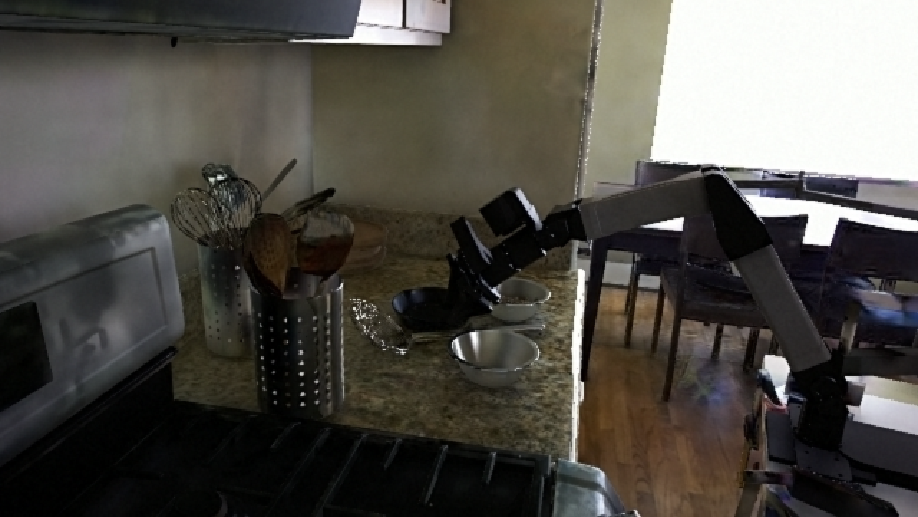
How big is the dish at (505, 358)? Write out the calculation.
True size ~ 12.6 cm
Edges: (453, 358), (537, 358)
Apparent size = 537 - 453 = 84 px
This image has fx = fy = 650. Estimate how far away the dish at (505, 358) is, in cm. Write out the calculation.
Distance = focal length * true size / apparent size = 650 * 12.6 / 84 = 97.5 cm
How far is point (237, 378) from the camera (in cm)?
96.3
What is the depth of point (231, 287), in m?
0.98
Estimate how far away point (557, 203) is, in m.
1.46
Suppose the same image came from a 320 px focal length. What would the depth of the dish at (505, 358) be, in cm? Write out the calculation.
Distance = focal length * true size / apparent size = 320 * 12.6 / 84 = 48.0 cm
